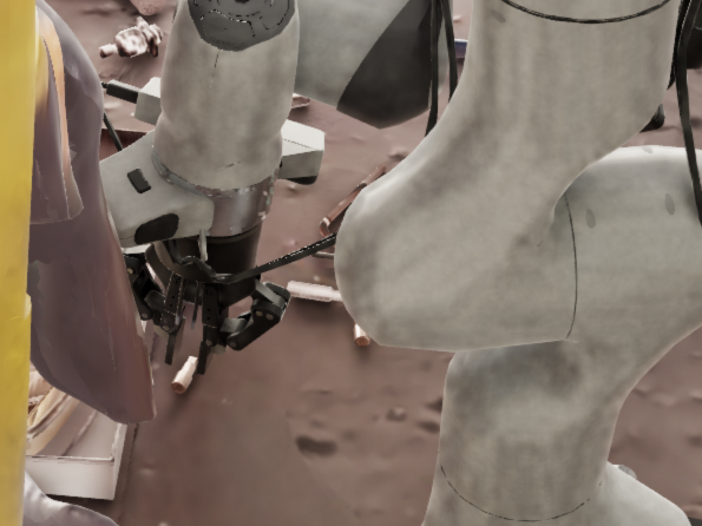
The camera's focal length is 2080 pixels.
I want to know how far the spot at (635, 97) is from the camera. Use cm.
110

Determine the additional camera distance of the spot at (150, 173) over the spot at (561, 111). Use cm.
31

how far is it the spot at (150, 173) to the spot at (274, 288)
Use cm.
15

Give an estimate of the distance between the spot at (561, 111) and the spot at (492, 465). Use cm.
29

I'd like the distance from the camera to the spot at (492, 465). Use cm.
130

